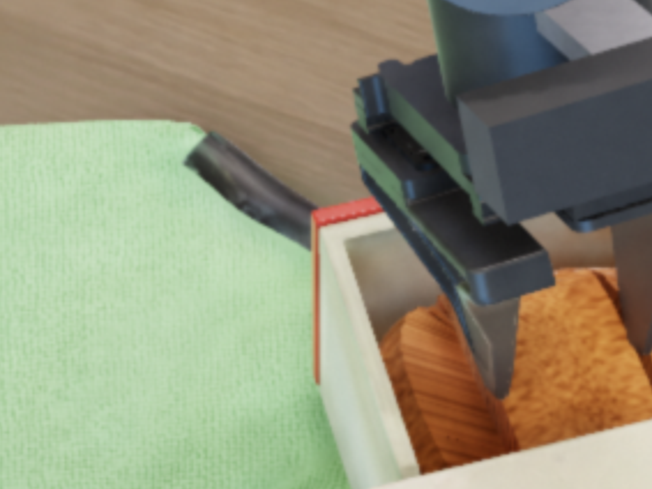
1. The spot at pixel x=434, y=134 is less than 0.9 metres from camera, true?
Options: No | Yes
No
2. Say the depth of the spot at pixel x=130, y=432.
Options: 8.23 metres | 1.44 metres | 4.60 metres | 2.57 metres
1.44 metres
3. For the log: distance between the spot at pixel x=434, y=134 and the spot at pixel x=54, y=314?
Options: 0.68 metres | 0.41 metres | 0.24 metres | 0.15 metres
0.24 metres
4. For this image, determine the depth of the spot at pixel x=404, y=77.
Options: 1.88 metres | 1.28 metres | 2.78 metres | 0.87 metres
1.28 metres
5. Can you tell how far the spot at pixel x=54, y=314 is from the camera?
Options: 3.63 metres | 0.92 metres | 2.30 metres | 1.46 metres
1.46 metres
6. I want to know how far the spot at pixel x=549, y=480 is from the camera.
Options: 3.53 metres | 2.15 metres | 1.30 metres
1.30 metres
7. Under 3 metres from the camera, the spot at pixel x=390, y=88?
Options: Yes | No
Yes
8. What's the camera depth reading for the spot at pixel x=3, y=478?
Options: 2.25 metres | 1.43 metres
1.43 metres
